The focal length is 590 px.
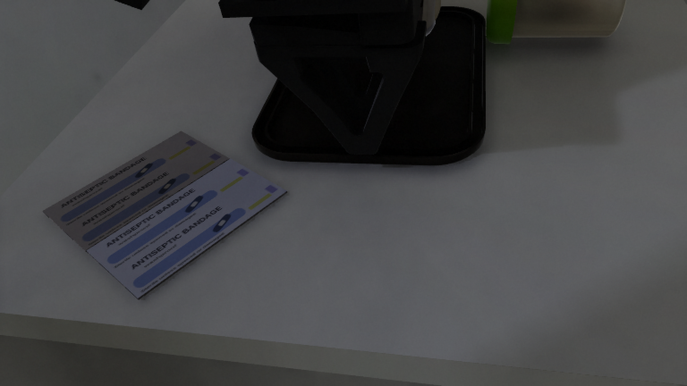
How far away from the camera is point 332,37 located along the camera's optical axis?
0.736 feet

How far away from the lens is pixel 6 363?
0.966 ft

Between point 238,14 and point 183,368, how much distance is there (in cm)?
15.6

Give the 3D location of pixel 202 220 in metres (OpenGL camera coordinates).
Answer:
(-0.070, -0.013, -0.290)

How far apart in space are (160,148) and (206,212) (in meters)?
0.070

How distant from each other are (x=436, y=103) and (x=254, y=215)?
0.431 ft

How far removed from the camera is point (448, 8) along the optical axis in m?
0.439

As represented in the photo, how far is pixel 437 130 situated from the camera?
0.327 m

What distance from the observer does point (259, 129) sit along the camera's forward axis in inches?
13.63

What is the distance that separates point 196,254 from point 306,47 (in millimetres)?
109

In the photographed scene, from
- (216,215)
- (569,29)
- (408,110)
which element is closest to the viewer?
(216,215)

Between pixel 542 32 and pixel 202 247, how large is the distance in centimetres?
25.1

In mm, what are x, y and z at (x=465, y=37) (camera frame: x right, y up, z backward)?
(84, 107, -407)

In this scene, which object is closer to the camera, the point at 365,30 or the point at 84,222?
the point at 365,30

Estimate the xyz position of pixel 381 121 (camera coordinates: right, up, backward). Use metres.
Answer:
(0.017, 0.033, -0.268)

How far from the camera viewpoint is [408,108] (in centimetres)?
34.7

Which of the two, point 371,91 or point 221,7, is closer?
point 221,7

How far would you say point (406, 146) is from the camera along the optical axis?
0.318m

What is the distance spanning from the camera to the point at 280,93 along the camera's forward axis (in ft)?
1.232

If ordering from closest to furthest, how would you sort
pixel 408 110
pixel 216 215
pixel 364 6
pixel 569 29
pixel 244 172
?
pixel 364 6, pixel 216 215, pixel 244 172, pixel 408 110, pixel 569 29

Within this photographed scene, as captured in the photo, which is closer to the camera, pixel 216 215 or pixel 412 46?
pixel 412 46

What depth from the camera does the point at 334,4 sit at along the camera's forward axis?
19.7cm

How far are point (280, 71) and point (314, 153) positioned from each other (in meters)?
0.085
